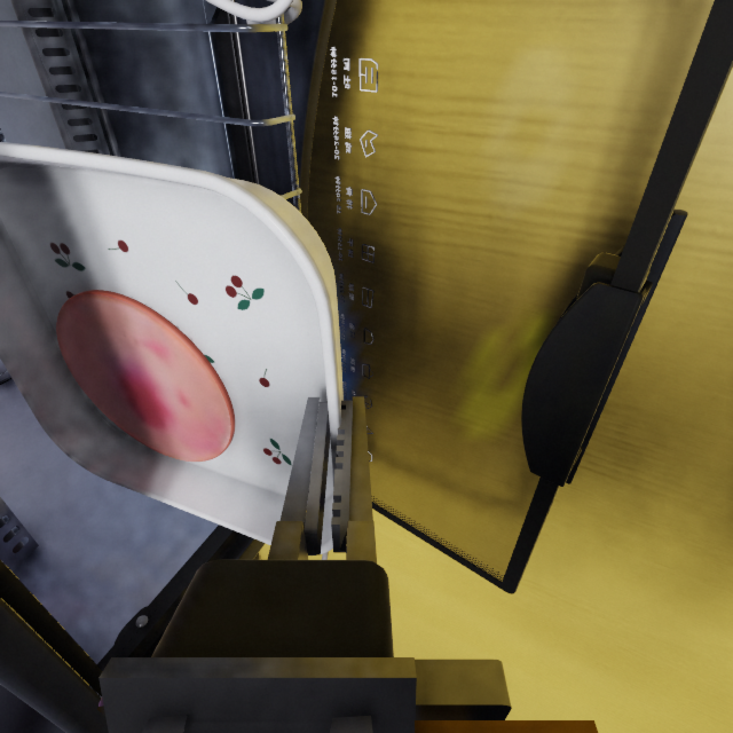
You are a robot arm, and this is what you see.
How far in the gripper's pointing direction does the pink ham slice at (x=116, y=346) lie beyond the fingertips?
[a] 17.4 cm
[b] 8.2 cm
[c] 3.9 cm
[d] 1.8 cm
c
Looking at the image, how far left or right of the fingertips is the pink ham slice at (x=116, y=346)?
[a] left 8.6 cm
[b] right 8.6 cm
a
